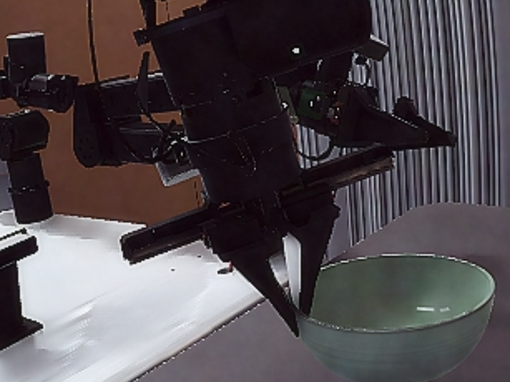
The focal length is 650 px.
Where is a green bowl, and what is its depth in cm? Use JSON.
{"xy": [389, 306], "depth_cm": 46.6}
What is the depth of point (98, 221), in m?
1.05
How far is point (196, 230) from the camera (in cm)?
37.5
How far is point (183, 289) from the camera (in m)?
0.73
